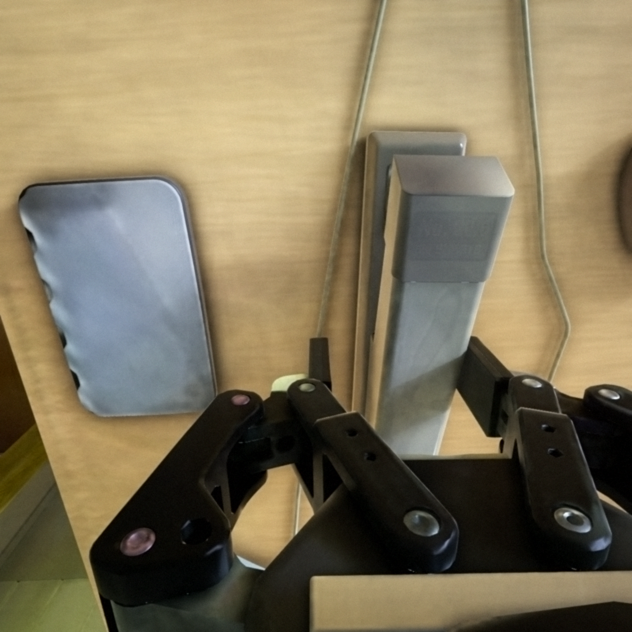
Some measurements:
the wire hanger at column 531, row 92 depth value: 6.4in
the grey rectangular case at column 86, row 258 compared to the surface at column 32, row 545, nearer: The grey rectangular case at column 86, row 258
distant one of the surface at column 601, row 193, the surface at column 456, row 583: The surface at column 601, row 193
the surface at column 235, row 552 compared to the surface at column 479, row 408, nearer: The surface at column 479, row 408
viewer distance to the surface at column 544, row 489: 3.1in
measured depth of the surface at column 469, row 272: 5.2in
the grey rectangular case at column 86, row 258 distance from the surface at column 235, row 552: 7.4in
